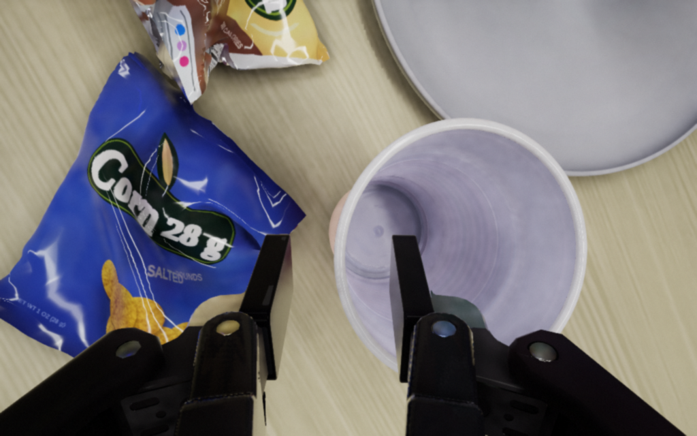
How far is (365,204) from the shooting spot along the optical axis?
0.268 metres

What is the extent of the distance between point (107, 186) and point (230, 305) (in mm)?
121

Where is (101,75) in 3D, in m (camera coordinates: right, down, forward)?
(-0.129, -0.074, 0.239)

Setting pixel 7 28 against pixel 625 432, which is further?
pixel 7 28

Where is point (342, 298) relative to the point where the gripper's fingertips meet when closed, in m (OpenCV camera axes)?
(0.000, 0.012, 0.007)

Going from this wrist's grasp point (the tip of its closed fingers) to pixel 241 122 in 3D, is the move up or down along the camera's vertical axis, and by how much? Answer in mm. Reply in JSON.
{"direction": "up", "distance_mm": 66}

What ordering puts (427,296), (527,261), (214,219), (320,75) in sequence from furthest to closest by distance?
(320,75) > (214,219) > (527,261) > (427,296)

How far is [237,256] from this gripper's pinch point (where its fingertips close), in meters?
0.105

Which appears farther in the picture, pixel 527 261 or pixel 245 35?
pixel 245 35

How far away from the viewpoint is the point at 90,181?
0.200 metres

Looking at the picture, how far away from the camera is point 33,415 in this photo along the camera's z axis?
0.075m

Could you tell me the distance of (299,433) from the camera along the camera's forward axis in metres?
0.267

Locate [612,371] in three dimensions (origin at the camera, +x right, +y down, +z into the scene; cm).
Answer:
(17.7, 10.3, 30.8)

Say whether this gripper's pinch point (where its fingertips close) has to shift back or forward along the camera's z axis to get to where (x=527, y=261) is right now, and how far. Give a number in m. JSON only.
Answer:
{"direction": "forward", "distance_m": 0.050}

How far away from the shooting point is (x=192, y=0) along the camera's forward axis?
7.31 inches

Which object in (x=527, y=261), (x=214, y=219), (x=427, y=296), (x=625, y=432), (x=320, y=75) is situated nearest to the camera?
(x=625, y=432)

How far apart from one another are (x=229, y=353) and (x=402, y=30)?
22.7 cm

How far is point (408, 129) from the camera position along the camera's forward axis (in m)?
0.273

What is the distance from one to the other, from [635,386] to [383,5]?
29.7 centimetres

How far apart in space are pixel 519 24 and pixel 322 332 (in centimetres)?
22.0

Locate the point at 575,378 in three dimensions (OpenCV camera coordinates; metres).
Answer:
(0.041, 0.029, 0.082)

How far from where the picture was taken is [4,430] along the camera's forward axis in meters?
0.073

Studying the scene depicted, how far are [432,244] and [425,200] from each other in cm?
2.6

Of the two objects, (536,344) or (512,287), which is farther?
(512,287)

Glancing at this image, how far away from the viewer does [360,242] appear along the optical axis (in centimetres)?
26.8

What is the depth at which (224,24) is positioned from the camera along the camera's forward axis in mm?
221

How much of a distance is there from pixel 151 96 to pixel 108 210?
0.059 m
